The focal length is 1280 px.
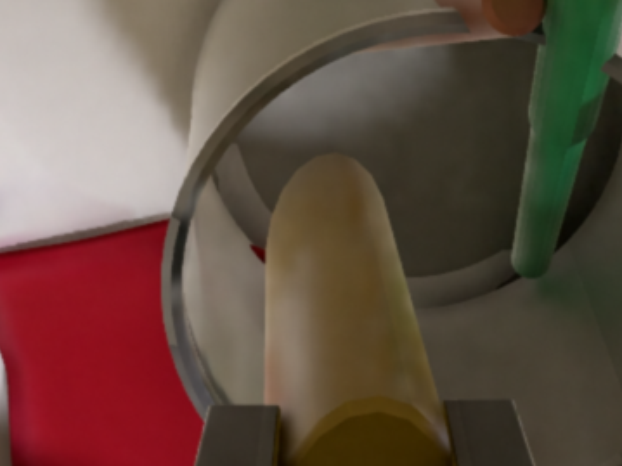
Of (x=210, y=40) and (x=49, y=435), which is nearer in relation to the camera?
(x=210, y=40)

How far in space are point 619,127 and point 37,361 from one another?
0.134 m

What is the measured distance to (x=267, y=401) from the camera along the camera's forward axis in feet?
0.439

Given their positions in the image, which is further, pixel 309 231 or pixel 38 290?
pixel 38 290

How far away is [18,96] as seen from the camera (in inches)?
10.68

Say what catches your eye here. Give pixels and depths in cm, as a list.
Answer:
- green stick (541, 226): 23.8 cm

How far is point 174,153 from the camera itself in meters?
0.275

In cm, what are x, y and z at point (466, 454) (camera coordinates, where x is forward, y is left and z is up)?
(10.9, -1.3, -1.9)

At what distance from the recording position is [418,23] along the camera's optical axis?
0.170m

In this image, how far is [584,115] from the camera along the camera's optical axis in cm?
18.7

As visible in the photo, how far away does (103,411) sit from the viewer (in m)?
0.277

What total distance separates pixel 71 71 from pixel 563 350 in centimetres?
11.7

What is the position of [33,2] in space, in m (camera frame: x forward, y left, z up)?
(0.265, 0.058, 0.048)

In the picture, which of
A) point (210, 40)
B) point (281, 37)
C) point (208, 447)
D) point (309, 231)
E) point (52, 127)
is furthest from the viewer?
point (52, 127)

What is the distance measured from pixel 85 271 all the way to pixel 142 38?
0.051 meters

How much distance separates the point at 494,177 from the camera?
0.909ft

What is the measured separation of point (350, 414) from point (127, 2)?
0.175 m

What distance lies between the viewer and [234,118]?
17.5 cm
